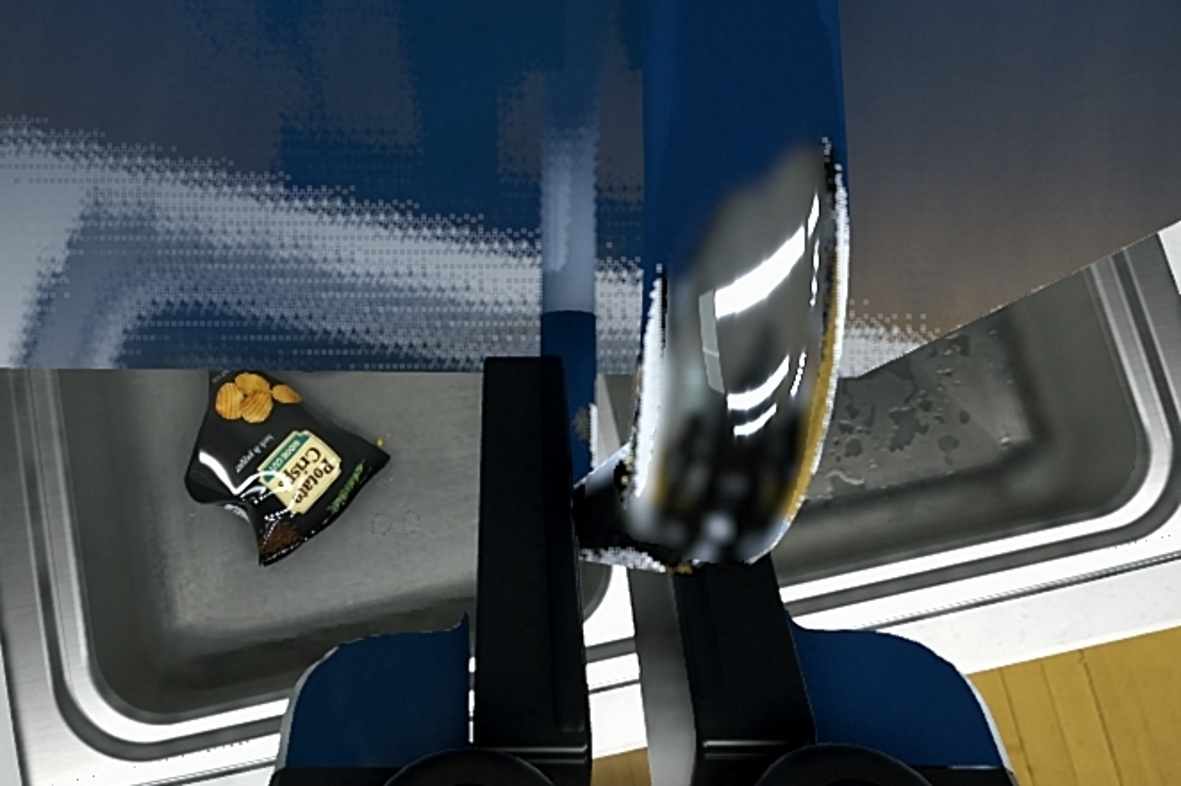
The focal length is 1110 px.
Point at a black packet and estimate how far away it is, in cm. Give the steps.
Position in the image: (277, 457)
Edges: (206, 404), (336, 520)
Span in pixels = √((336 − 206)² + (520 − 404)²) = 174 px
True span ≈ 13.3 cm
Depth = focal length × true span / span in pixels = 1110 × 13.3 / 174 = 84.8 cm
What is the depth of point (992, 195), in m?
0.093
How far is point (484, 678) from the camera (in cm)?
6.9
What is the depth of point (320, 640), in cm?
84.5
